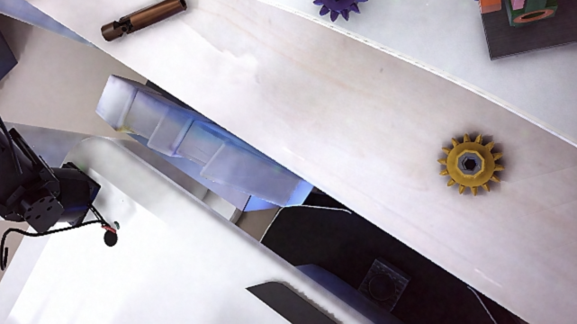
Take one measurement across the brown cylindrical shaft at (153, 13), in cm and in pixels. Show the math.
Actual span ≈ 11.0 cm
Edges: (102, 35), (185, 0)
Apparent span = √((185 - 102)² + (35 - 0)²) = 90 px
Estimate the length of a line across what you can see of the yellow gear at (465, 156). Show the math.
Actual span ≈ 5.6 cm
Edges: (452, 137), (489, 190)
Apparent span = √((489 - 452)² + (190 - 137)²) = 65 px
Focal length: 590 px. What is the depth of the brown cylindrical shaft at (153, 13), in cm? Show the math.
Distance = focal length × actual span / apparent span = 590 × 11.0 / 90 = 72.1 cm
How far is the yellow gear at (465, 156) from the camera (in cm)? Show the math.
Distance = focal length × actual span / apparent span = 590 × 5.6 / 65 = 50.8 cm
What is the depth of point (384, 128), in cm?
58.8
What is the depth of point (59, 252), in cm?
69.6
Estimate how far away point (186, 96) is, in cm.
68.1
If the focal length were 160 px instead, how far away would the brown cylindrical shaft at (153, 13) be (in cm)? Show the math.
Distance = focal length × actual span / apparent span = 160 × 11.0 / 90 = 19.6 cm
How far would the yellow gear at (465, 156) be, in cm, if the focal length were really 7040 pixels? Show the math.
Distance = focal length × actual span / apparent span = 7040 × 5.6 / 65 = 606.5 cm
